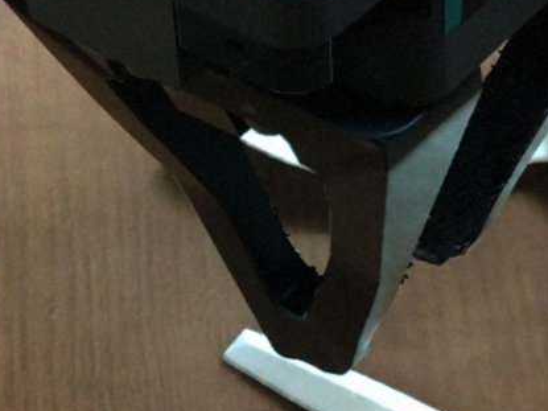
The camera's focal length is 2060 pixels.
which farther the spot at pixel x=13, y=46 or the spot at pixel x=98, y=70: spot at pixel x=13, y=46
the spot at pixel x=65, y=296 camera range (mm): 402
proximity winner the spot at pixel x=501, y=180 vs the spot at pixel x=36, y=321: spot at pixel x=501, y=180
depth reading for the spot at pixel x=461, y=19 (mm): 246
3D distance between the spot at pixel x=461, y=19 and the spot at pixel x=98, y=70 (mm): 62
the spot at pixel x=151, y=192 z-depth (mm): 424
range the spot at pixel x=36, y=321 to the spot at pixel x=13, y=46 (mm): 91
